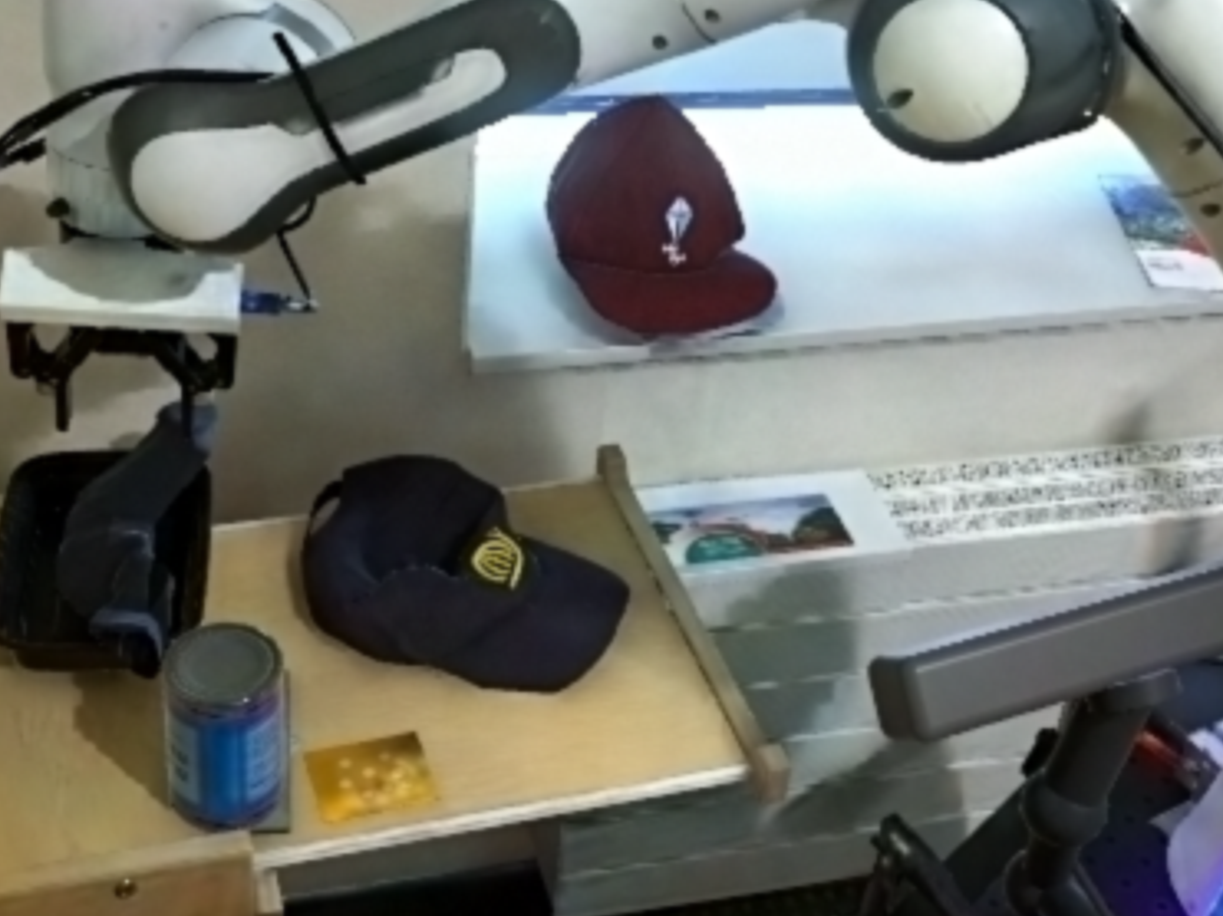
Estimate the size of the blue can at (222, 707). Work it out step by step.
Actual span ≈ 13.5 cm
Edges: (222, 622), (222, 832)
Span in pixels = 832 − 622 = 210 px
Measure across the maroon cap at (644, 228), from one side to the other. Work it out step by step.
Actual span ≈ 16.9 cm
Edges: (563, 266), (734, 188)
Span in pixels = √((734 − 563)² + (266 − 188)²) = 188 px
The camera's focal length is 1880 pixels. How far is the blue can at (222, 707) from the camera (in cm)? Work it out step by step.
Distance = focal length × actual span ÷ span in pixels = 1880 × 13.5 ÷ 210 = 120.9 cm
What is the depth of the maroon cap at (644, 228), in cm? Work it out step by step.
Distance = focal length × actual span ÷ span in pixels = 1880 × 16.9 ÷ 188 = 169.0 cm
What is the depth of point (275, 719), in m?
1.18
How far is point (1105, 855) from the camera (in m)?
1.21
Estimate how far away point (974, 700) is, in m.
0.64
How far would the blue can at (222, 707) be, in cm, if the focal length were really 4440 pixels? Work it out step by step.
Distance = focal length × actual span ÷ span in pixels = 4440 × 13.5 ÷ 210 = 285.4 cm
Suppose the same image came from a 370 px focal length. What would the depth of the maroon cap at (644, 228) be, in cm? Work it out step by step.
Distance = focal length × actual span ÷ span in pixels = 370 × 16.9 ÷ 188 = 33.3 cm
